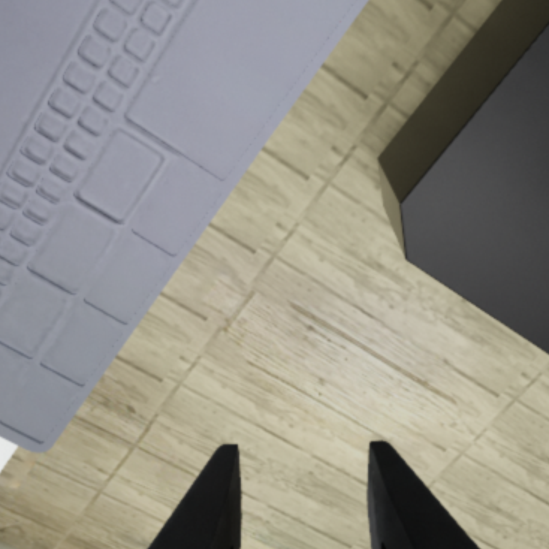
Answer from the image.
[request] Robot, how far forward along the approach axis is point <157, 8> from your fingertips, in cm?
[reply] About 11.2 cm.
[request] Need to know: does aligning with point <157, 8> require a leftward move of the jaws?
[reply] Yes
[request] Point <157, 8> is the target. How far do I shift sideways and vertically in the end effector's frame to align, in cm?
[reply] Left 4.0 cm and up 6.6 cm.
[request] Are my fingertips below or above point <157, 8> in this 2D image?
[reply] Below.
